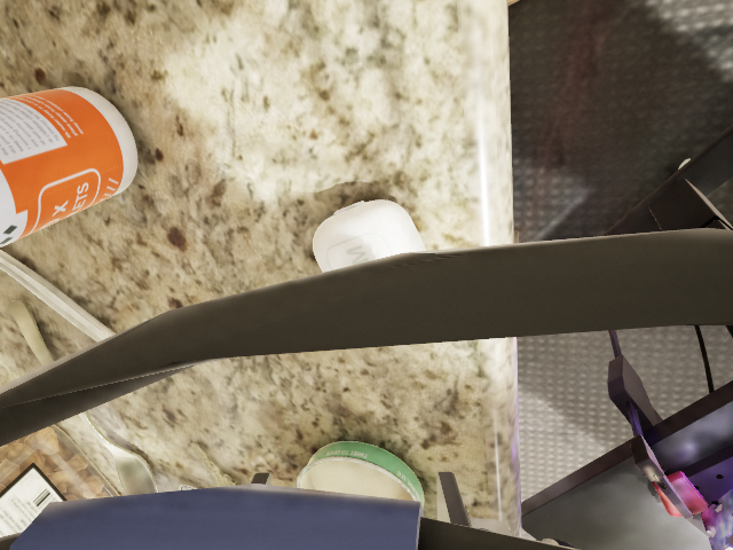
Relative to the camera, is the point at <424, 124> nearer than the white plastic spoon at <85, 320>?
Yep.
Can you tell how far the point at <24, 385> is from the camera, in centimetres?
3.2 cm.
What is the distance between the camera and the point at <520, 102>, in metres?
1.067 m.
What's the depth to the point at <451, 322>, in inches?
0.9 in.
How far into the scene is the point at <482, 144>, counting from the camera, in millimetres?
189 mm.
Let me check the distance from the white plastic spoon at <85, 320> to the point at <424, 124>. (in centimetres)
22.7 cm.
